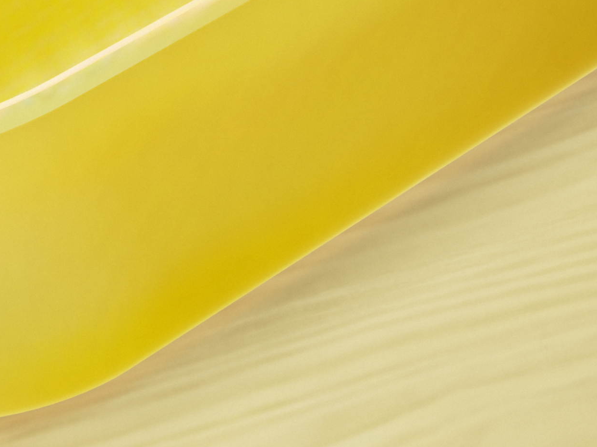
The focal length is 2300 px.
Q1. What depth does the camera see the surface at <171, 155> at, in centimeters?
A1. About 44.5 cm from the camera.

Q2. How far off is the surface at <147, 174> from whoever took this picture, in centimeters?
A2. About 44.3 cm.

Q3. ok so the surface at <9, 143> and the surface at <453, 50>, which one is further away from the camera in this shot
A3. The farther one is the surface at <453, 50>.

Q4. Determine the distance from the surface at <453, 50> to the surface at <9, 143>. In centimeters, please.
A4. Estimated: 11.1 cm.

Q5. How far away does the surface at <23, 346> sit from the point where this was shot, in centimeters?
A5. About 44.4 cm.

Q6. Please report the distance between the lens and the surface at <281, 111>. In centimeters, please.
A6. 46.0 cm, roughly.

